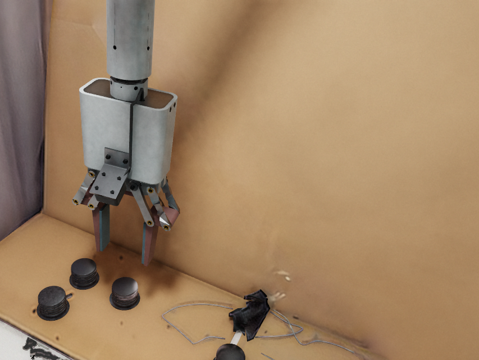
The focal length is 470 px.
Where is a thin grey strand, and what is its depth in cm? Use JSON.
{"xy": [290, 334], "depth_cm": 56.3}
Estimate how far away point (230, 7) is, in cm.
49.8
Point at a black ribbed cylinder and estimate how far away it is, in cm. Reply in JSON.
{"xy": [51, 309], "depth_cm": 54.7}
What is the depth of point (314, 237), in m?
0.540
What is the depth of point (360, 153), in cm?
48.8
